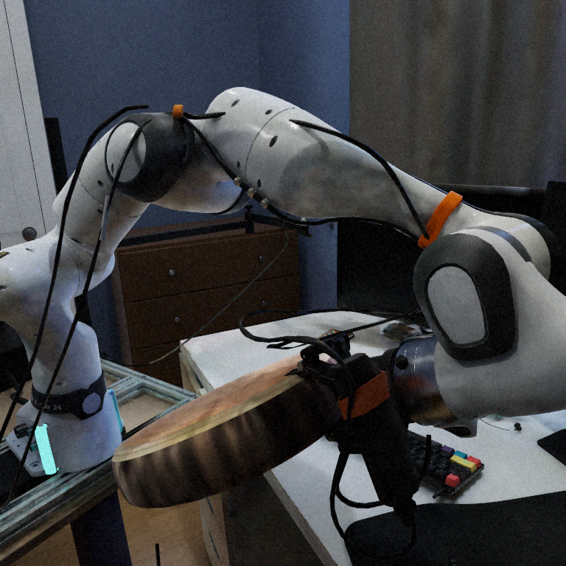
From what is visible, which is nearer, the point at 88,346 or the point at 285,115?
the point at 285,115

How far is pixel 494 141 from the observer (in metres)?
1.236

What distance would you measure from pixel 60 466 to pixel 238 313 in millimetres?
1454

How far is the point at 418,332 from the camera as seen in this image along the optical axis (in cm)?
144.4

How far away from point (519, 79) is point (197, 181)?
875 mm

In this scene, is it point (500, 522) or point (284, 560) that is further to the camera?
point (284, 560)

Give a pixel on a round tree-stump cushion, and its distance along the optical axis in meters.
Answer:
(231, 430), 0.577 meters

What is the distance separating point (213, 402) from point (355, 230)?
76.0 cm

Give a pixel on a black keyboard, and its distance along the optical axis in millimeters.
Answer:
(443, 466), 850 millimeters

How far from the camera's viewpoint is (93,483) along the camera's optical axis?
2.854ft

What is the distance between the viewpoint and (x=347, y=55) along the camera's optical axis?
1842 millimetres

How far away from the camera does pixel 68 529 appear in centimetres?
181.5

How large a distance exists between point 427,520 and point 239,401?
37.4 centimetres

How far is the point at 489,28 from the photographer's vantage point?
3.870 feet

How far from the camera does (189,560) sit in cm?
165.8

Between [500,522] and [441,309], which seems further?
[500,522]

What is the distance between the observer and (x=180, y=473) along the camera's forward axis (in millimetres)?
580

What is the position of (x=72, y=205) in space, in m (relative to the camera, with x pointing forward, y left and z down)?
(0.719, 0.295, -0.109)

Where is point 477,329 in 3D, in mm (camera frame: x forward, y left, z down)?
(430, -164, 39)
